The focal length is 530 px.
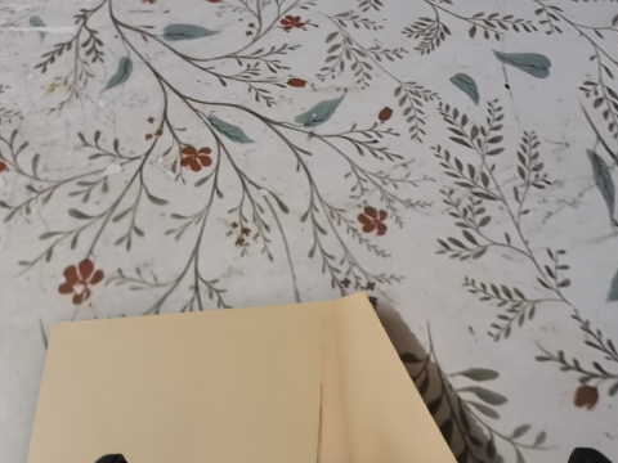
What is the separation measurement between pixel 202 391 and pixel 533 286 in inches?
5.46

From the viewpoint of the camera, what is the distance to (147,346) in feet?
0.666

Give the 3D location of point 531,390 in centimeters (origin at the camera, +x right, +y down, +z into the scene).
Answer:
(8.3, 6.0, 19.4)

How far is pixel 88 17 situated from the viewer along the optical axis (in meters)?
0.307

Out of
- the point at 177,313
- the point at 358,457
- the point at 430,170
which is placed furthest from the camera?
the point at 430,170

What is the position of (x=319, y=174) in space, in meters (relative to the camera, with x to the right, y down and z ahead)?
(0.005, -0.027, 0.247)

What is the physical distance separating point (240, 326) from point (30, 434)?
0.270 feet

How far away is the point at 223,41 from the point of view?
29.4 centimetres

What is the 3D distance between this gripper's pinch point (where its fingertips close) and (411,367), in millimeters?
109

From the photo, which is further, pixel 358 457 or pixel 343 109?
pixel 343 109

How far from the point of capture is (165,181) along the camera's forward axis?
247mm

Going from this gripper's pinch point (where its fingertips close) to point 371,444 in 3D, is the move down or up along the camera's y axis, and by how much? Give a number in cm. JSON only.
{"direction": "down", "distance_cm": 2.6}

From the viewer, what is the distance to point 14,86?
28.0cm

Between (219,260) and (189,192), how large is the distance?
0.039m

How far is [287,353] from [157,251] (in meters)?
0.074

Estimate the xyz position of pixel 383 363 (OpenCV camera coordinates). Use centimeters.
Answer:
(2.6, 4.6, 18.2)

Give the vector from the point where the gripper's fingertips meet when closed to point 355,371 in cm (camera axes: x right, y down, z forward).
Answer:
(1.0, 0.6, 9.5)

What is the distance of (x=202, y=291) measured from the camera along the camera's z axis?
21.8 centimetres

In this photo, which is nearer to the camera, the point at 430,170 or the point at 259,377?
the point at 259,377

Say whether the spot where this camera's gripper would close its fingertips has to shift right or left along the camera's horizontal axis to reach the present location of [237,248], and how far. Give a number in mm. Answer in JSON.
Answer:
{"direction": "left", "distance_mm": 38}

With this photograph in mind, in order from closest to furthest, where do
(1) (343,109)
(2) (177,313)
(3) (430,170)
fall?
(2) (177,313) → (3) (430,170) → (1) (343,109)

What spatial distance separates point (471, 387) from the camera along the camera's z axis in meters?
0.195

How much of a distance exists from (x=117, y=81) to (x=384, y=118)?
0.141m

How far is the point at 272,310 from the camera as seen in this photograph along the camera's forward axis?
210 mm

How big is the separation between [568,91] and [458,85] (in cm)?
5.7

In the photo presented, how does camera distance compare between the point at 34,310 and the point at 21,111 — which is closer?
the point at 34,310

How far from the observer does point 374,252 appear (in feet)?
0.739
